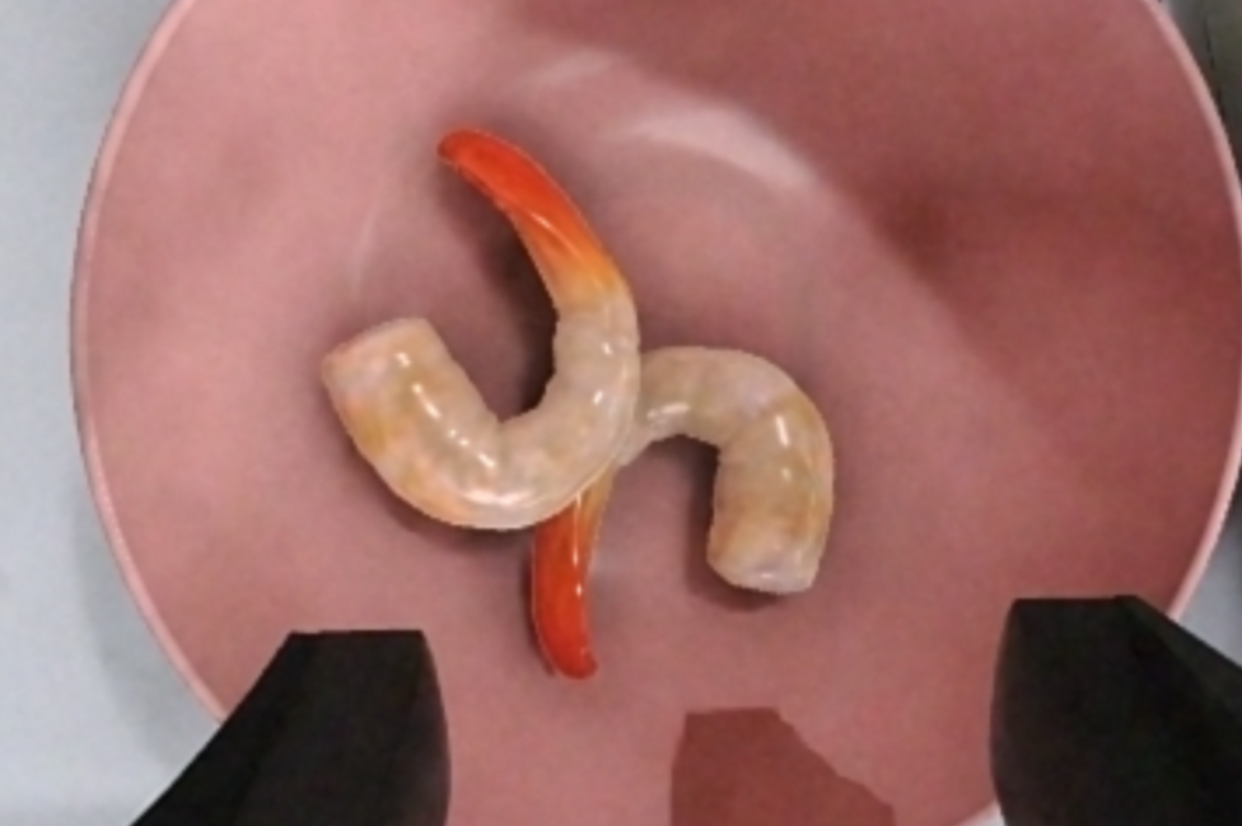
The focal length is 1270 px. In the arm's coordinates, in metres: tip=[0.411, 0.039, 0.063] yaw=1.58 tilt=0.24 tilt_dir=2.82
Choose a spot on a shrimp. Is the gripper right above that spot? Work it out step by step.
Shrimp: at (575, 442)
Going straight down, the gripper lands at: (663, 503)
Offset right in the image ≈ -0.013 m
Offset up in the image ≈ 0.014 m
Image right, in the arm's axes = (cos(yaw), sin(yaw)) = (cos(1.58), sin(1.58)) = (-0.009, 1.000)
Image up, in the arm's axes = (-sin(yaw), cos(yaw)) = (-1.000, -0.009)
Move = offset right × image right + offset up × image up = -0.013 × (-0.009, 1.000) + 0.014 × (-1.000, -0.009) = (-0.014, -0.013) m
New position = tip + move = (0.411, 0.039) + (-0.014, -0.013) = (0.397, 0.026) m
Distance to move = √((-0.014)² + (-0.013)²) = 0.019 m
Lined up (within 0.02 m)? 0.019 < 0.02, so yes
